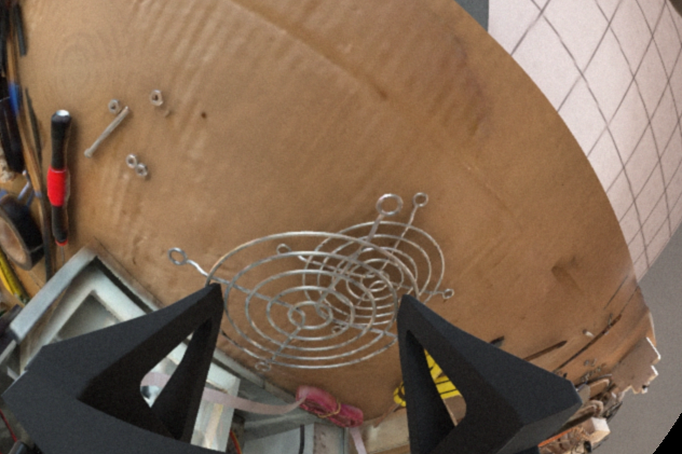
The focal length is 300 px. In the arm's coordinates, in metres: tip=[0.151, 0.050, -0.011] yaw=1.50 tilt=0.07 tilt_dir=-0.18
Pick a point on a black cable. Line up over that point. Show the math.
Black cable: at (11, 77)
Spot straight below the gripper: (315, 242)
Gap right in the picture ≈ -0.202 m
Gap up in the picture ≈ 0.099 m
Picture right, in the arm's axes = (cos(yaw), sin(yaw)) = (cos(1.50), sin(1.50)) = (0.071, 0.997)
Picture up, in the arm's axes = (-sin(yaw), cos(yaw)) = (-0.997, 0.071)
Move = gap right * picture right + gap up * picture up = -0.202 * (0.071, 0.997) + 0.099 * (-0.997, 0.071) = (-0.113, -0.194) m
Target = tip + move = (0.151, 0.050) + (-0.113, -0.194) = (0.038, -0.144) m
Length of the move = sqrt((-0.113)^2 + (-0.194)^2) = 0.225 m
Lined up before moving (within 0.02 m)? 0.225 >= 0.02, so no
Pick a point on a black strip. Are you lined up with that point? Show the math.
Black strip: at (2, 126)
Spot straight below the gripper: (315, 242)
Gap right in the picture ≈ -0.219 m
Gap up in the picture ≈ 0.067 m
Picture right, in the arm's axes = (cos(yaw), sin(yaw)) = (cos(1.50), sin(1.50)) = (0.071, 0.997)
Picture up, in the arm's axes = (-sin(yaw), cos(yaw)) = (-0.997, 0.071)
Move = gap right * picture right + gap up * picture up = -0.219 * (0.071, 0.997) + 0.067 * (-0.997, 0.071) = (-0.082, -0.214) m
Target = tip + move = (0.151, 0.050) + (-0.082, -0.214) = (0.069, -0.164) m
Length of the move = sqrt((-0.082)^2 + (-0.214)^2) = 0.229 m
Lined up (within 0.02 m)? 0.229 >= 0.02, so no
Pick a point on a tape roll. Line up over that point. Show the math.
Tape roll: at (17, 217)
Spot straight below the gripper: (315, 242)
Gap right in the picture ≈ -0.225 m
Gap up in the picture ≈ -0.002 m
Picture right, in the arm's axes = (cos(yaw), sin(yaw)) = (cos(1.50), sin(1.50)) = (0.071, 0.997)
Picture up, in the arm's axes = (-sin(yaw), cos(yaw)) = (-0.997, 0.071)
Move = gap right * picture right + gap up * picture up = -0.225 * (0.071, 0.997) + (-0.002) * (-0.997, 0.071) = (-0.014, -0.224) m
Target = tip + move = (0.151, 0.050) + (-0.014, -0.224) = (0.137, -0.174) m
Length of the move = sqrt((-0.014)^2 + (-0.224)^2) = 0.224 m
Lined up before moving (within 0.02 m)? 0.224 >= 0.02, so no
